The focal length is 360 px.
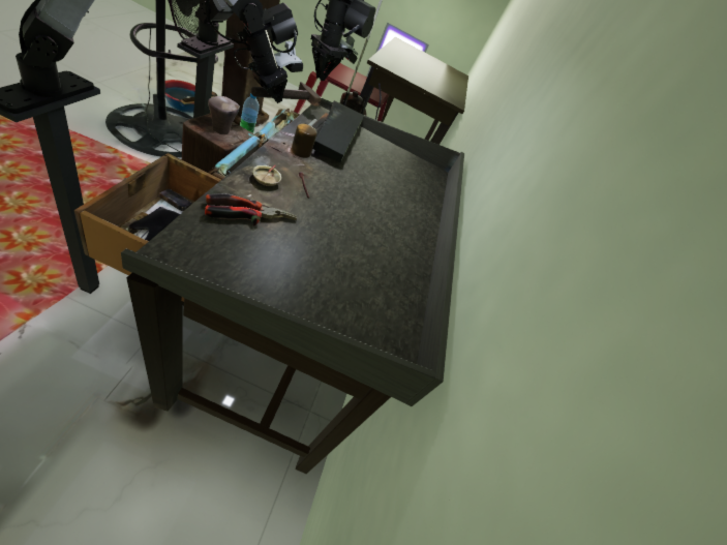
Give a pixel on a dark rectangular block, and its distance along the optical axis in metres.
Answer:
(343, 118), 1.146 metres

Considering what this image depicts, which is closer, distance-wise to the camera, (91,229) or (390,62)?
(91,229)

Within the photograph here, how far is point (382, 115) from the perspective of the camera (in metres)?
2.522

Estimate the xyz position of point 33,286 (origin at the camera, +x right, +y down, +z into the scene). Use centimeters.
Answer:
(-107.6, 4.7, 112.8)

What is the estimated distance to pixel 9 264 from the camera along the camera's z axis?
1.143 meters

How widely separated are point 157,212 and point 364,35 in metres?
0.703

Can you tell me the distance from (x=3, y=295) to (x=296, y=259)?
104.9 cm

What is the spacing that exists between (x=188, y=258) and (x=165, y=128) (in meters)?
1.582

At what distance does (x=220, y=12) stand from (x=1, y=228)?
1060 mm

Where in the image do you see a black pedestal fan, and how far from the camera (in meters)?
(161, 120), 1.817 meters

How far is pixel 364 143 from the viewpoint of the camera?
119.3 centimetres

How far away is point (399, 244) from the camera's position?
903 millimetres

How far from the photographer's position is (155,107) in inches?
70.27

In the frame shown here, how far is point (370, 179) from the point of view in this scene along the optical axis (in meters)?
1.056

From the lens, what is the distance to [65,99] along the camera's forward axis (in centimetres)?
74.5

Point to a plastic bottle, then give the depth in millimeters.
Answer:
(247, 117), 1971 millimeters

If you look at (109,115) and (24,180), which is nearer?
(24,180)

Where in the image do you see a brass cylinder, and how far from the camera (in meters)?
(303, 132), 0.934 meters

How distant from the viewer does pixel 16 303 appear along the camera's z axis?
3.533 ft

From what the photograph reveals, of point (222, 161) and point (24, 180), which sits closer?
point (222, 161)

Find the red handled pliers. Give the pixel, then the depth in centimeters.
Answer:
[231, 203], 74.3 centimeters

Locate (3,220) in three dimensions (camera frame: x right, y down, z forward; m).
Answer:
(-1.285, -0.185, 1.227)
